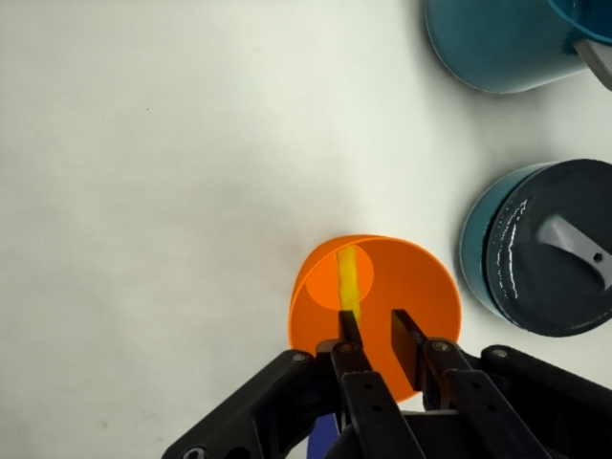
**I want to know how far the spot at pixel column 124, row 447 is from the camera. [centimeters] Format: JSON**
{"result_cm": 21.9}

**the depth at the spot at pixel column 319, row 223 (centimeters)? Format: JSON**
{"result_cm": 21.3}

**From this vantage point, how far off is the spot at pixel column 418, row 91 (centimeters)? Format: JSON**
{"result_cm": 20.8}

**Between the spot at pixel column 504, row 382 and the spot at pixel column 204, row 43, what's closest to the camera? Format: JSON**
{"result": "spot at pixel column 504, row 382"}

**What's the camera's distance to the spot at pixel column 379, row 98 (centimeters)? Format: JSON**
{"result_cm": 20.6}

